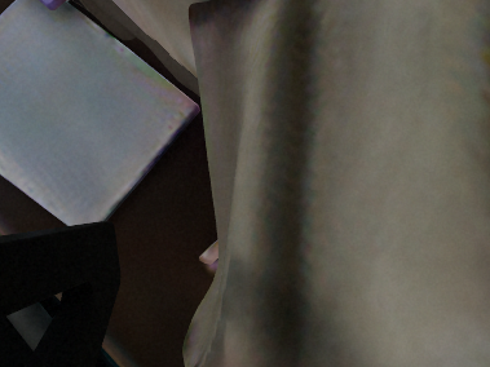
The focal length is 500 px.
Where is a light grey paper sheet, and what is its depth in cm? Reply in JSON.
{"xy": [54, 91], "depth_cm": 28.0}
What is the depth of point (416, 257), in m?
0.082
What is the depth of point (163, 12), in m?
0.197
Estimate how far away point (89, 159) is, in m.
0.271
